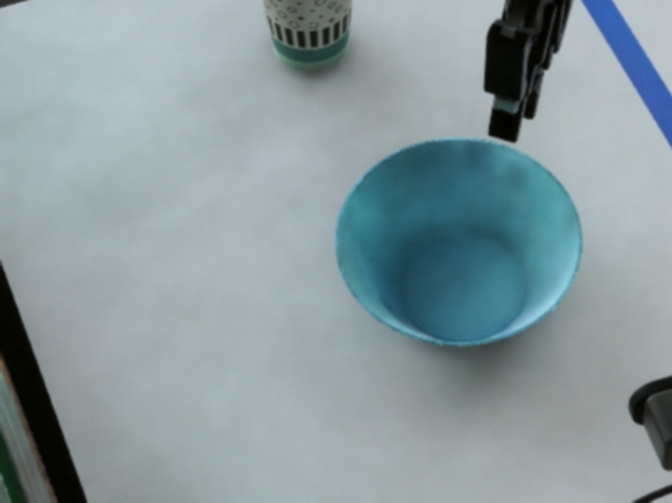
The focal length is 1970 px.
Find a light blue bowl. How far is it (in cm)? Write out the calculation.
Position in the image: (459, 238)
Endpoints: (335, 242), (582, 242)
Size in the image = 582 - 335 = 247 px
Physical size: about 17.3 cm
Depth = focal length * physical size / size in the image = 1970 * 17.3 / 247 = 138.0 cm
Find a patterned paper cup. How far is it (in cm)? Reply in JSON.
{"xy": [318, 0], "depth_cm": 146.8}
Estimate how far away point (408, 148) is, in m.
1.418
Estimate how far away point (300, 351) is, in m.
1.391
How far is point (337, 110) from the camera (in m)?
1.523
